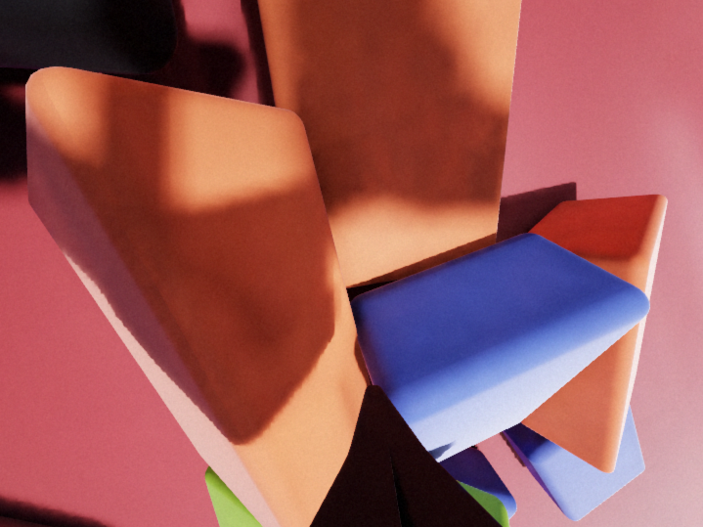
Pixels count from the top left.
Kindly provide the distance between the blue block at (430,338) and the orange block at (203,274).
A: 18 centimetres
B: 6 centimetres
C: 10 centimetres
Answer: C: 10 centimetres
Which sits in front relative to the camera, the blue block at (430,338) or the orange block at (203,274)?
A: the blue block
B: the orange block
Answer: B: the orange block
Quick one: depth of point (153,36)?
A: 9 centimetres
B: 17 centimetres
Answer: A: 9 centimetres
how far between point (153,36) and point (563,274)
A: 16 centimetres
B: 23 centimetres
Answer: B: 23 centimetres
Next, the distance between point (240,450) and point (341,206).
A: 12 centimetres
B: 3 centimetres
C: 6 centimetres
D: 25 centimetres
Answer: A: 12 centimetres
